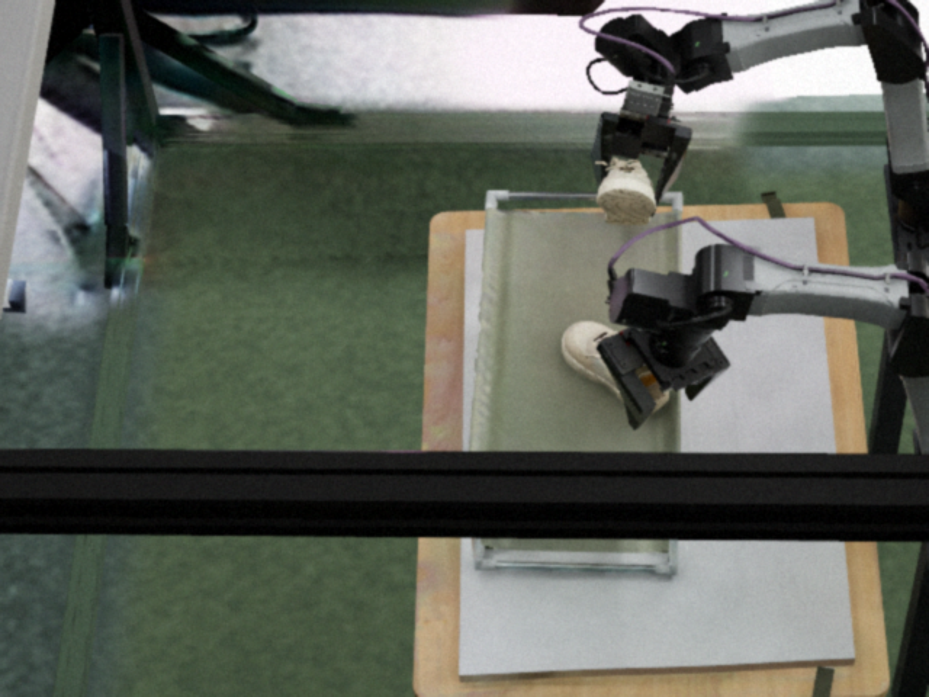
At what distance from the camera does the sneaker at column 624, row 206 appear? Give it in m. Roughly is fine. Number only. 2.9
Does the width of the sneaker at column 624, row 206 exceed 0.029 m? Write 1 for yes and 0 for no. 1
